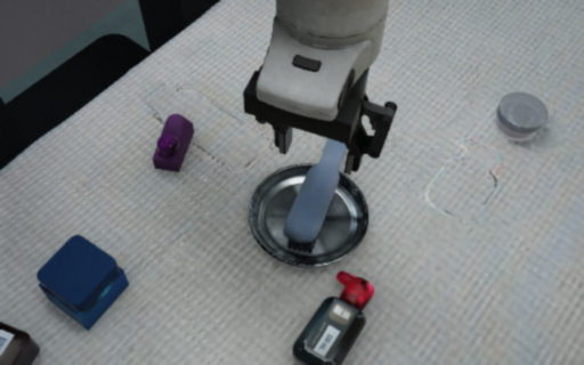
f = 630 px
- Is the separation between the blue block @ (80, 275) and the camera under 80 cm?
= yes
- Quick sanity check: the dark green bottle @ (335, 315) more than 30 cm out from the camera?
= yes
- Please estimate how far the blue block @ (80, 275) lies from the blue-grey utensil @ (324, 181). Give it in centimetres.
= 28.4
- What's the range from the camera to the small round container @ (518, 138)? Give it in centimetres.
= 82.0
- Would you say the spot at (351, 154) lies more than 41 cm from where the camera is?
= yes
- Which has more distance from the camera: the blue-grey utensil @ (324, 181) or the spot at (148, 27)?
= spot at (148, 27)
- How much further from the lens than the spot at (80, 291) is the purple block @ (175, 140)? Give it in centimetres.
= 13.0
